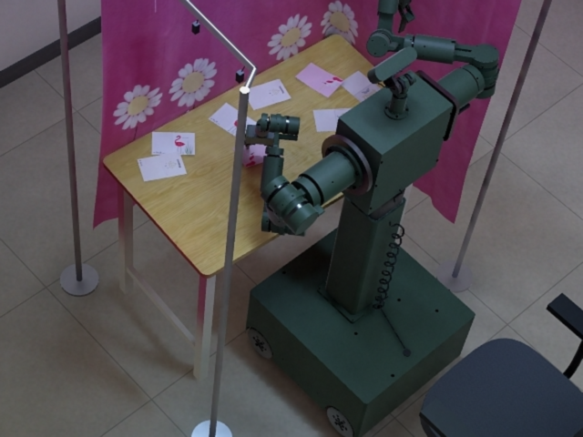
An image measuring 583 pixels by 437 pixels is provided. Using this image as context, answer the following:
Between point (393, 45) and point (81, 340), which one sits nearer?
point (393, 45)

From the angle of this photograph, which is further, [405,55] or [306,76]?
[306,76]

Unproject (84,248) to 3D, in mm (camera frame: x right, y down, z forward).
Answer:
(-770, 110, 4964)

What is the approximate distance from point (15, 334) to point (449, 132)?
5.772 ft

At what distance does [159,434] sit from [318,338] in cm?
63.9

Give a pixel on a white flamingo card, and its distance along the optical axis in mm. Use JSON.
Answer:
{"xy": [187, 141], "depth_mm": 4354}

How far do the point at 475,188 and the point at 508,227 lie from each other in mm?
216

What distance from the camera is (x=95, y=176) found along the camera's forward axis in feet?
16.954

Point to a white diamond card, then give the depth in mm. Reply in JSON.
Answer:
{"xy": [159, 166], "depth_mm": 4283}

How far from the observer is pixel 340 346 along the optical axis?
4.446 meters

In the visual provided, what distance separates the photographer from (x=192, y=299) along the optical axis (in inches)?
191.80

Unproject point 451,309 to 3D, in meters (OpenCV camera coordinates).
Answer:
(0.548, 0.311, 4.576)

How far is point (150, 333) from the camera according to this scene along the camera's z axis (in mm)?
4771

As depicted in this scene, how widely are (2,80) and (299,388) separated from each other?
5.855 feet

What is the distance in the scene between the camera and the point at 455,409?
415.2 cm

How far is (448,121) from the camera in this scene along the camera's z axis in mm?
3904

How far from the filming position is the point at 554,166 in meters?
5.411

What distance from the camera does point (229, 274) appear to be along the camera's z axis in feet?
12.195

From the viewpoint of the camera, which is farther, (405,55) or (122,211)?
(122,211)
